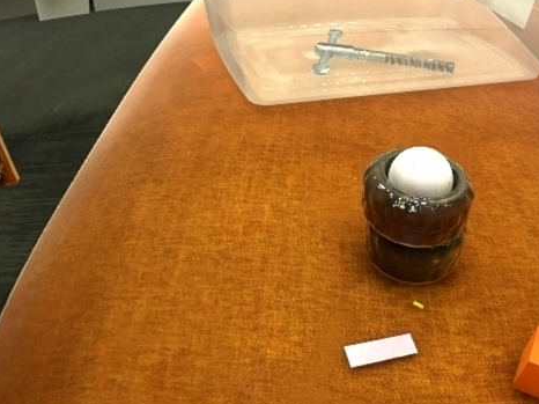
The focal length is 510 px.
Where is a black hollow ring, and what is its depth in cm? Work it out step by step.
Position in the image: (415, 213)
Edge pixels: (363, 188), (470, 209)
Apparent size = √((470 − 363)² + (209 − 188)²) = 109 px
Actual size ≈ 5.9 cm
Depth = focal length × actual size / apparent size = 510 × 5.9 / 109 = 27.6 cm
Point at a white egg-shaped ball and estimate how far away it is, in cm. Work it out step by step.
Position in the image: (427, 171)
Edge pixels: (388, 171), (451, 171)
Apparent size = 451 − 388 = 63 px
Actual size ≈ 3.4 cm
Depth = focal length × actual size / apparent size = 510 × 3.4 / 63 = 27.5 cm
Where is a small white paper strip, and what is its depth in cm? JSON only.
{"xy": [363, 357], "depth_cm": 25.6}
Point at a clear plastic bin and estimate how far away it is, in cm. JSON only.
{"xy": [453, 20], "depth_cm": 41.2}
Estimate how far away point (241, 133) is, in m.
0.42
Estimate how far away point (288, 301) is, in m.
0.29
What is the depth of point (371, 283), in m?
0.30
